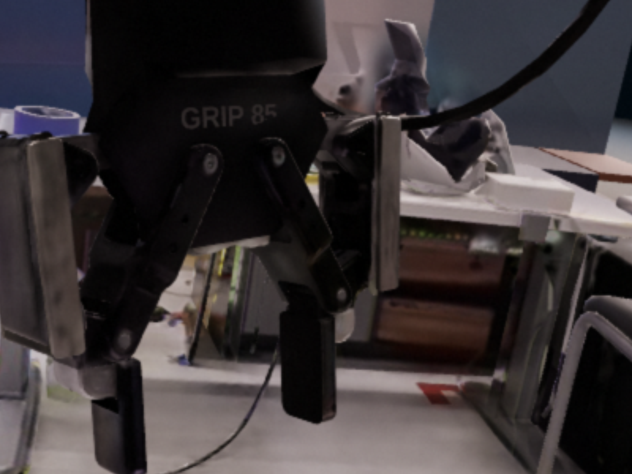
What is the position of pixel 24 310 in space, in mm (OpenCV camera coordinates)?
(-80, 20, 277)

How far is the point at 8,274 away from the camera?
28.1 centimetres

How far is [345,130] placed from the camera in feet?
1.135

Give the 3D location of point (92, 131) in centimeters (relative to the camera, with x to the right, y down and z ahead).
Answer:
(-6.4, -3.0, 29.3)

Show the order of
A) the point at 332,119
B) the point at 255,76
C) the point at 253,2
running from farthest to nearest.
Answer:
the point at 332,119
the point at 255,76
the point at 253,2

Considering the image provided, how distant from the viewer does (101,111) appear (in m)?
0.296

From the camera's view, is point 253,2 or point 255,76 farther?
point 255,76

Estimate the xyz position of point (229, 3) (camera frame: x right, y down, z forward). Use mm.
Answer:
(-23, -63, 279)

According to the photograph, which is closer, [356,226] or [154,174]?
[154,174]

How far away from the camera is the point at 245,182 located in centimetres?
31.7

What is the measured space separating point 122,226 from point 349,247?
0.091 metres

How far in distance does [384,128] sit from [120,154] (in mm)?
98

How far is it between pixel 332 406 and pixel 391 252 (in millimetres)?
57

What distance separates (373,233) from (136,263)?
0.094 m

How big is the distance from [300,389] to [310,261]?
51 millimetres

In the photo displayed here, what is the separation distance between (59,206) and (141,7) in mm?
59

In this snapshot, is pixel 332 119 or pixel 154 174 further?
pixel 332 119

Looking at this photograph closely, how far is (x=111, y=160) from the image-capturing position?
0.289m

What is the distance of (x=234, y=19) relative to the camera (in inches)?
11.05

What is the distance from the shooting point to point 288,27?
290mm

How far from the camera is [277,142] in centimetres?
31.5

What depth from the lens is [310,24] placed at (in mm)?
300

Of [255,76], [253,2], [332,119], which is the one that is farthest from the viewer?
[332,119]
